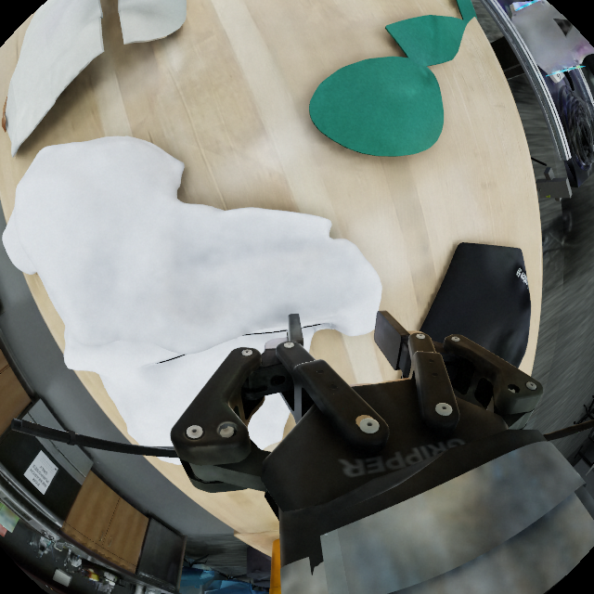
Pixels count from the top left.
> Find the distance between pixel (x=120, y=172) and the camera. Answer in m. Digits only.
0.128
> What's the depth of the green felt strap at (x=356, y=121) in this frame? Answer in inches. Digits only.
6.6
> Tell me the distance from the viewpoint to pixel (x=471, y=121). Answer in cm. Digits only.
18.3
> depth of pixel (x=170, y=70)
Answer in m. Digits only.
0.150
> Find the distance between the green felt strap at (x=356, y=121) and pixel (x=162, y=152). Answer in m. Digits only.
0.147
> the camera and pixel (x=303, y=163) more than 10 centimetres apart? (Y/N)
Y
